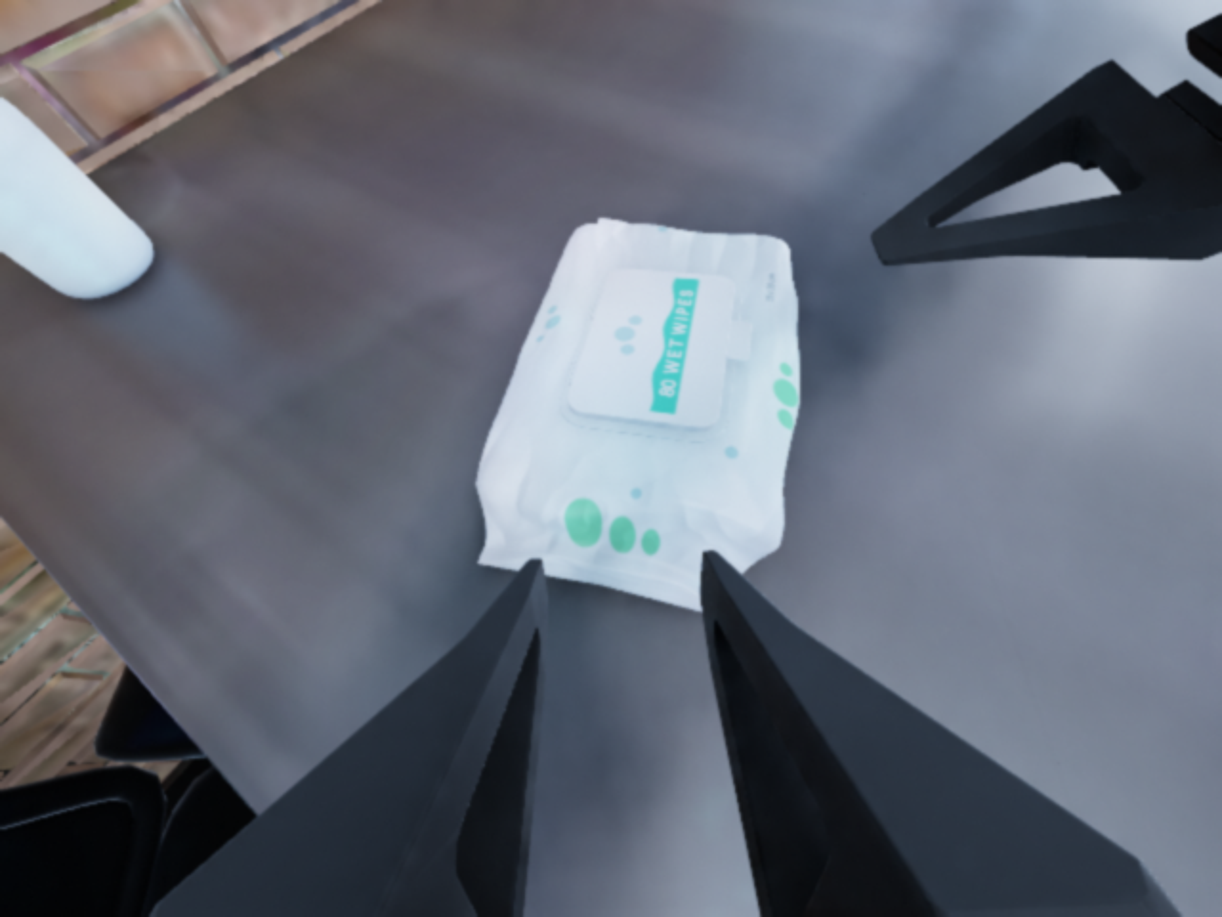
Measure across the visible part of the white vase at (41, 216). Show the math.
True size ≈ 6.2 cm
Edge pixels: (5, 254), (83, 173)
Apparent size = √((83 - 5)² + (254 - 173)²) = 112 px
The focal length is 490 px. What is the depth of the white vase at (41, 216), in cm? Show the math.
Distance from the camera = focal length · true size / apparent size = 490 · 6.2 / 112 = 27.1 cm
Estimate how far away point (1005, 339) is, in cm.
26.2
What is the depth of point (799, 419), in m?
0.247
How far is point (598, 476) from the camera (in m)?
0.187
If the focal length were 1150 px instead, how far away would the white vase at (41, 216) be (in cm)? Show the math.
Distance from the camera = focal length · true size / apparent size = 1150 · 6.2 / 112 = 63.7 cm
